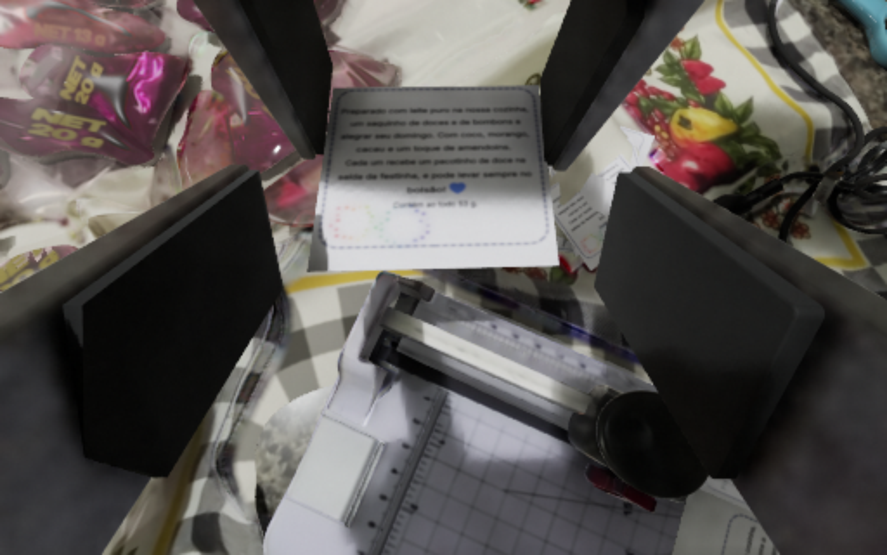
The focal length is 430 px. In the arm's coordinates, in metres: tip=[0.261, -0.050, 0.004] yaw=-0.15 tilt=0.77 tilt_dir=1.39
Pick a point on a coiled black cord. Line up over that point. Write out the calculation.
Coiled black cord: at (870, 189)
Going straight down, the gripper lands at: (439, 248)
Error right in the picture ≈ 0.258 m
Error up in the picture ≈ 0.079 m
Picture right, in the arm's axes = (cos(yaw), sin(yaw)) = (cos(-0.15), sin(-0.15)) = (0.989, -0.149)
Picture up, in the arm's axes = (-sin(yaw), cos(yaw)) = (0.149, 0.989)
Move = error right × picture right + error up × picture up = 0.258 × (0.989, -0.149) + 0.079 × (0.149, 0.989) = (0.267, 0.040) m
New position = tip + move = (0.261, -0.050) + (0.267, 0.040) = (0.528, -0.010) m
Length of the move = √(0.267² + 0.040²) = 0.270 m
Already lined up (within 0.02 m)? 0.270 ≥ 0.02, so no
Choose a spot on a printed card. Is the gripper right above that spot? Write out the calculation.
Printed card: at (480, 144)
Going straight down, the gripper lands at: (439, 248)
Error right in the picture ≈ 0.011 m
Error up in the picture ≈ 0.031 m
Picture right, in the arm's axes = (cos(yaw), sin(yaw)) = (cos(-0.15), sin(-0.15)) = (0.989, -0.149)
Picture up, in the arm's axes = (-sin(yaw), cos(yaw)) = (0.149, 0.989)
Move = error right × picture right + error up × picture up = 0.011 × (0.989, -0.149) + 0.031 × (0.149, 0.989) = (0.015, 0.029) m
New position = tip + move = (0.261, -0.050) + (0.015, 0.029) = (0.276, -0.021) m
Length of the move = √(0.015² + 0.029²) = 0.033 m
Lined up (within 0.02 m)? 0.033 ≥ 0.02, so no
